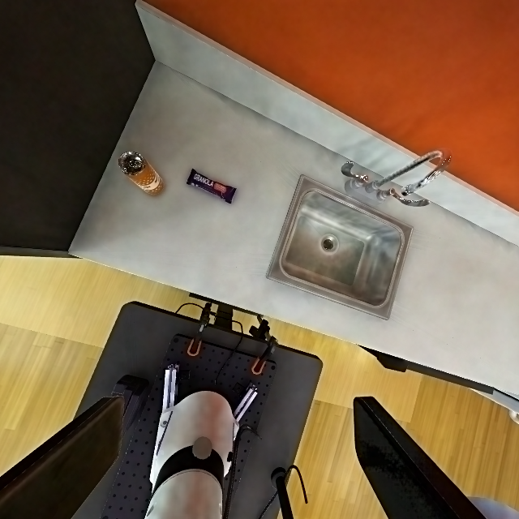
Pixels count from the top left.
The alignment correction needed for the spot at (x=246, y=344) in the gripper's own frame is 2.9 cm to the left and 14.7 cm down.
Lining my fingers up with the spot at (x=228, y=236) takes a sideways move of 8.8 cm to the left.
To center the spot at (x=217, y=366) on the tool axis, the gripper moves 10.6 cm to the left and 19.7 cm down.
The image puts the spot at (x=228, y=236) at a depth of 49.1 cm.
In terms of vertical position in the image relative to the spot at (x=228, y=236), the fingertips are further down.
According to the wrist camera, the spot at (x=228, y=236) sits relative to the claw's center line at 16.9 cm up.
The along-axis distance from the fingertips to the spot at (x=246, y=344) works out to 40.8 cm.
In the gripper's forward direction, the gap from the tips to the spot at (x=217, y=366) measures 38.5 cm.
